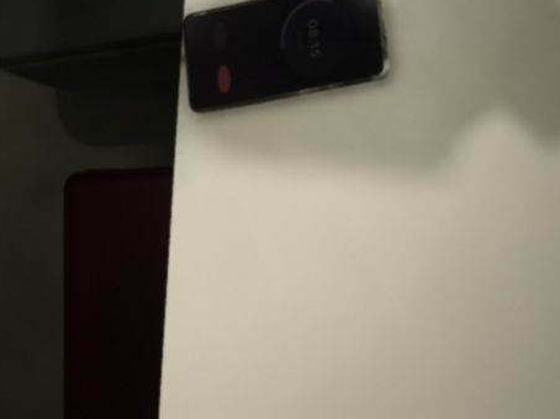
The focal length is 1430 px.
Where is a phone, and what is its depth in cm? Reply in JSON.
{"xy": [275, 63], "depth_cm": 114.4}
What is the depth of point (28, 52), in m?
1.781
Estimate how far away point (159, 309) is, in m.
1.516
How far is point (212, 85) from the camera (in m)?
1.164
